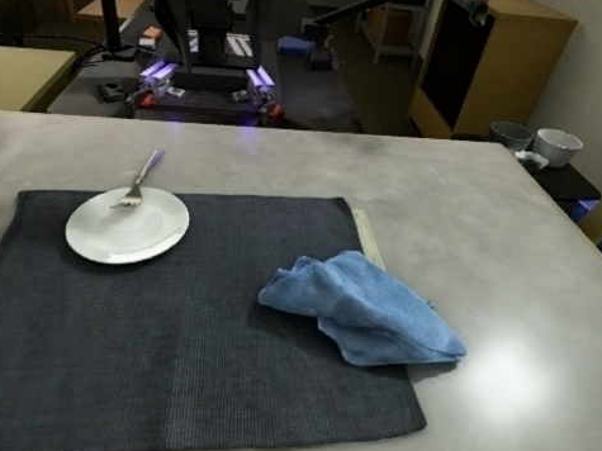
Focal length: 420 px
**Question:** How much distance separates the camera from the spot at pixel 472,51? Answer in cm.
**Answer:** 190.4 centimetres.

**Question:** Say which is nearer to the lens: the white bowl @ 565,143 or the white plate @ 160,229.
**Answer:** The white plate.

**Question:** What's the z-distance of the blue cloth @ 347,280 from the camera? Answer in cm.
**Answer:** 44.2 centimetres.

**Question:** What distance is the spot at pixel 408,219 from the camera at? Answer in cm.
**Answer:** 59.3 centimetres.

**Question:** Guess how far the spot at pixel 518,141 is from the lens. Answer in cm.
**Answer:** 134.0 centimetres.

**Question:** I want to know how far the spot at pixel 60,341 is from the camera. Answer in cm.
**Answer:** 38.4 centimetres.

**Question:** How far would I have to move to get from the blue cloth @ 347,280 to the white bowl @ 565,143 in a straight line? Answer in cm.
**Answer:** 134.7 centimetres.

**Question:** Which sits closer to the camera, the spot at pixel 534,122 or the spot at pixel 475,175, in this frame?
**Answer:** The spot at pixel 475,175.

